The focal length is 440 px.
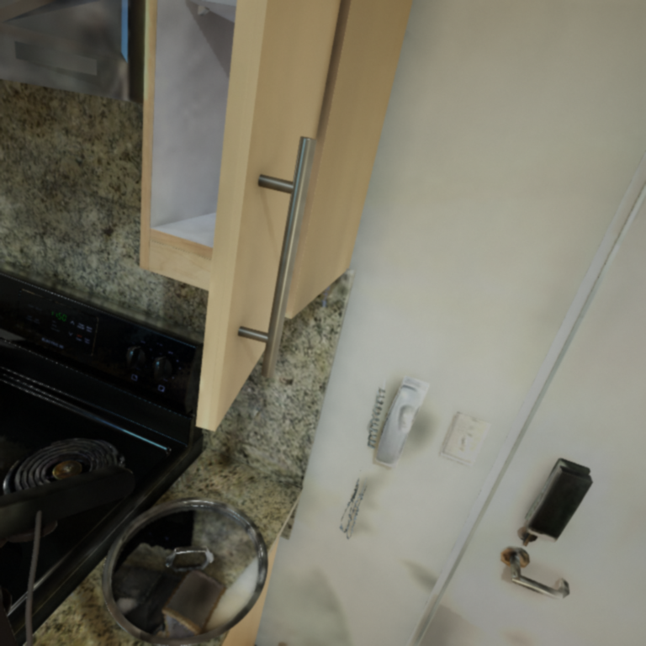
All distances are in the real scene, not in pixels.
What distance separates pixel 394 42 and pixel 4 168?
945mm

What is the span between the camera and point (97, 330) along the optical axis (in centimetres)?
102.4

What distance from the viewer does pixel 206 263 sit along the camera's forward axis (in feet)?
2.076

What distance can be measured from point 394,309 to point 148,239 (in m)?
0.473

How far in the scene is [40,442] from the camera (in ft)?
3.299

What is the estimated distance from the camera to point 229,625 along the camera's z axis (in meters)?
0.778

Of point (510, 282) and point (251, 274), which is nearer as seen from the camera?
point (251, 274)

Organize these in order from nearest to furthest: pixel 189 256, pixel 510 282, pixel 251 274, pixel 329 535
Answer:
pixel 251 274, pixel 189 256, pixel 510 282, pixel 329 535

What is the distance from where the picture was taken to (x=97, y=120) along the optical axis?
36.19 inches

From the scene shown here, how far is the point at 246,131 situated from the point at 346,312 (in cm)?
64.8

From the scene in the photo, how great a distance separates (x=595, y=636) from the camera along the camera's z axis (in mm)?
995

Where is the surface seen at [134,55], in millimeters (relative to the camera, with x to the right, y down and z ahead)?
(-231, -327, 540)

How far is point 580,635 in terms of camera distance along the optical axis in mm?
1007

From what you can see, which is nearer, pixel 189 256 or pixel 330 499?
pixel 189 256

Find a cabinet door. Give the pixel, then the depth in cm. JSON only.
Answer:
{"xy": [285, 30], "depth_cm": 30.2}

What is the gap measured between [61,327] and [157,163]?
2.069 ft

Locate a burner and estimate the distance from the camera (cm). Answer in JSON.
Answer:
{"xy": [66, 446], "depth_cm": 99.3}

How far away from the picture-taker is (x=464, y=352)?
865mm

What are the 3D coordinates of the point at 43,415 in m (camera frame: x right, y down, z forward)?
(-0.686, 0.228, 1.080)
